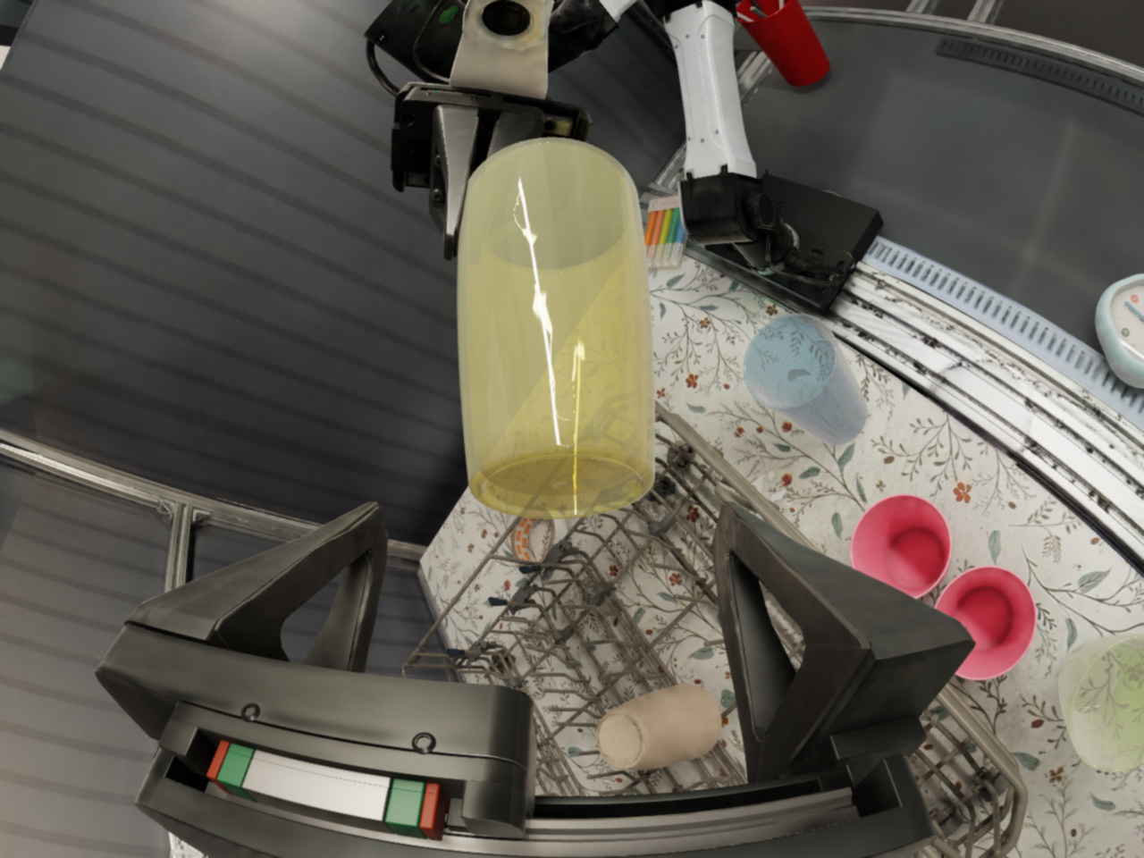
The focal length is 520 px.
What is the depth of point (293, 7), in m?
0.41
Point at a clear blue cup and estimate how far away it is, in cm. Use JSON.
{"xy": [801, 371], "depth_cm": 46.7}
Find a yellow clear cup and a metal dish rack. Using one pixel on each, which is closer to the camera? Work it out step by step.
Yellow clear cup: pixel (528, 294), depth ≈ 16.2 cm
Metal dish rack: pixel (767, 511), depth ≈ 34.9 cm
Comparison: 16.2 < 34.9
Closer: yellow clear cup
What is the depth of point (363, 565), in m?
0.13
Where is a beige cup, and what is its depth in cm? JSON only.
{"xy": [667, 741], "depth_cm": 37.1}
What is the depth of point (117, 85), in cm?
34.2
